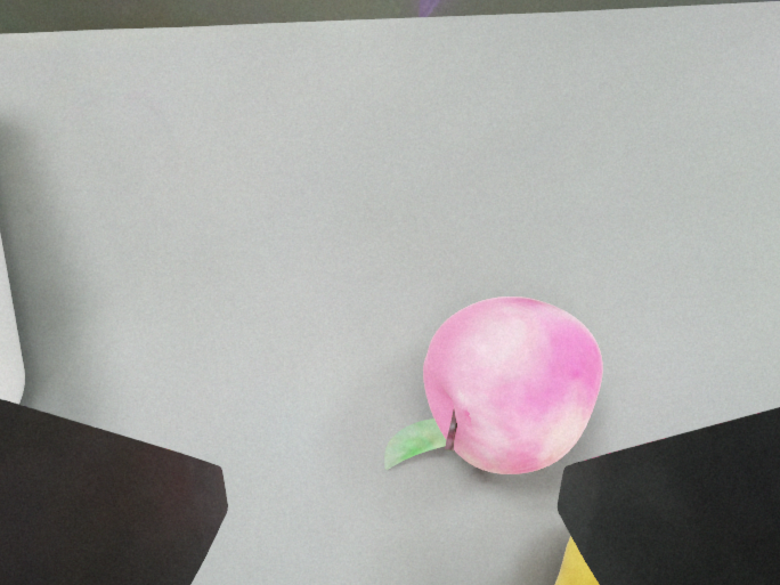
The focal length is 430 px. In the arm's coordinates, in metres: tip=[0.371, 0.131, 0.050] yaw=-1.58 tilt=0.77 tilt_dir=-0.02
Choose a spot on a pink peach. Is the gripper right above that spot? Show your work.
Pink peach: pixel (485, 400)
Spot straight below the gripper: (385, 513)
Gap right in the picture ≈ 0.035 m
Gap up in the picture ≈ 0.034 m
Picture right, in the arm's axes = (cos(yaw), sin(yaw)) = (cos(-1.58), sin(-1.58)) = (-0.009, -1.000)
Picture up, in the arm's axes = (-sin(yaw), cos(yaw)) = (1.000, -0.009)
Move = gap right × picture right + gap up × picture up = 0.035 × (-0.009, -1.000) + 0.034 × (1.000, -0.009) = (0.034, -0.035) m
Target = tip + move = (0.371, 0.131) + (0.034, -0.035) = (0.405, 0.096) m
Length of the move = √(0.034² + (-0.035)²) = 0.049 m
Lined up (within 0.02 m)? 0.049 ≥ 0.02, so no
